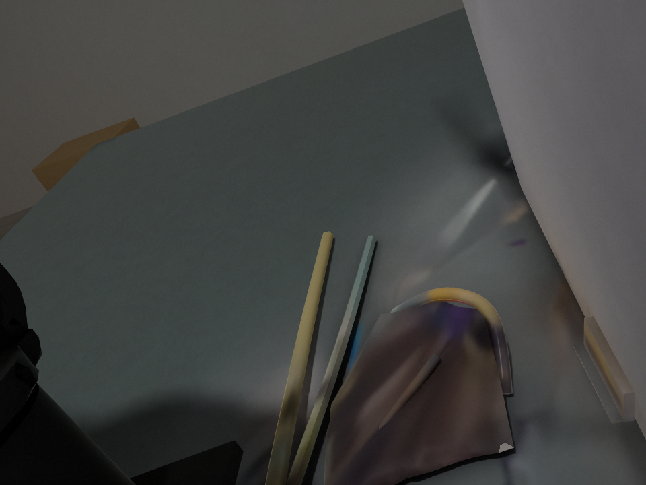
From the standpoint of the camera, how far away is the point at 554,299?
338 mm

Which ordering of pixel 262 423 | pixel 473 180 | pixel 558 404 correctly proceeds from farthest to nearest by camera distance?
1. pixel 473 180
2. pixel 262 423
3. pixel 558 404

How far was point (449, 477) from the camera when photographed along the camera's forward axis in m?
0.267

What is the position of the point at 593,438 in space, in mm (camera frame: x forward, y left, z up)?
(256, -143, -104)

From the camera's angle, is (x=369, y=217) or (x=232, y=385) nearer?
(x=232, y=385)

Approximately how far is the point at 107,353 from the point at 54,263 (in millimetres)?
302

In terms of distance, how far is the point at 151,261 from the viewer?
608 mm

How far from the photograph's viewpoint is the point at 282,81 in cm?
108.6

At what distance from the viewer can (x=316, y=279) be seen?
432mm

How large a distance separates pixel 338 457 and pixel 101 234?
58.6 centimetres

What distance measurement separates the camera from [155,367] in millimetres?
437

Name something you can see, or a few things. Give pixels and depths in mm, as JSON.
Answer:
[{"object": "thin dark stick", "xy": [431, 364], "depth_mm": 298}, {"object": "yellow cable", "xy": [278, 472], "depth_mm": 283}, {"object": "brown sheet", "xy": [465, 368], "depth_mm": 292}]

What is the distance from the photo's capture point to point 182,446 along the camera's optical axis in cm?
35.3

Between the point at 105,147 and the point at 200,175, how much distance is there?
52.3cm

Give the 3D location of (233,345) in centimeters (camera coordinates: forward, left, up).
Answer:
(42.2, 7.7, -8.9)

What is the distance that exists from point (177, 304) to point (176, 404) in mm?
138

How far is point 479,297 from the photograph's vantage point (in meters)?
0.316
